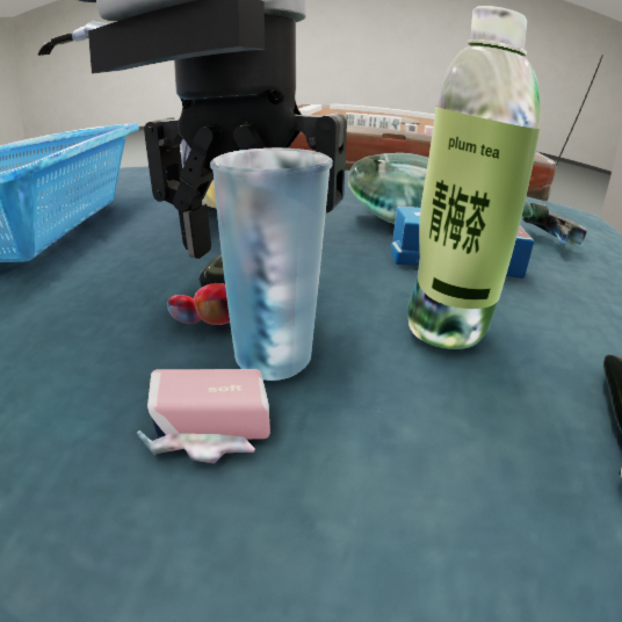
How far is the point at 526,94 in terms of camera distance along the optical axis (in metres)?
0.174

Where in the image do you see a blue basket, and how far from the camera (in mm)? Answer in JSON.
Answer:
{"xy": [11, 211], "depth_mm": 311}

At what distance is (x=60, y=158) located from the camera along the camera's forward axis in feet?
1.070

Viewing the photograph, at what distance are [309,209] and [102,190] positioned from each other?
0.397 meters

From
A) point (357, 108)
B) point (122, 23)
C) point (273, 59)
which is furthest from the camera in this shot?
point (357, 108)

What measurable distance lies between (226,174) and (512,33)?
162mm

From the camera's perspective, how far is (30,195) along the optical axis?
0.319m

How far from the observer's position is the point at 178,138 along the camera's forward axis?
0.883 feet

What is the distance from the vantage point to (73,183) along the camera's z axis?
1.280 ft

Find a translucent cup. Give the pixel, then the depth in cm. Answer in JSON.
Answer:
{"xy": [289, 194], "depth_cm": 17.2}

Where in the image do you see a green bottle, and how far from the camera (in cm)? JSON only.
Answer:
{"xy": [503, 84], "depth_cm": 17.3}

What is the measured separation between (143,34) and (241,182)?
0.095 metres

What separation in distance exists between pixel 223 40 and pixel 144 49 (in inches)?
1.73

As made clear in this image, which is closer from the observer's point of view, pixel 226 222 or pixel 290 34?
pixel 226 222

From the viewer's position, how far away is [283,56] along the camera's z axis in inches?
8.33

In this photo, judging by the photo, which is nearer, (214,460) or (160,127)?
(214,460)

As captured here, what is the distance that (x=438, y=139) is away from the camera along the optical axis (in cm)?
20.9

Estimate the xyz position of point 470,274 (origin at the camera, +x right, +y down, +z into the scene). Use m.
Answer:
(0.090, -0.022, 0.226)

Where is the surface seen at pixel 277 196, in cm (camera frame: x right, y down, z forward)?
(-1.4, -4.8, 17.2)

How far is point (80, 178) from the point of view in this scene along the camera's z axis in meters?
0.400
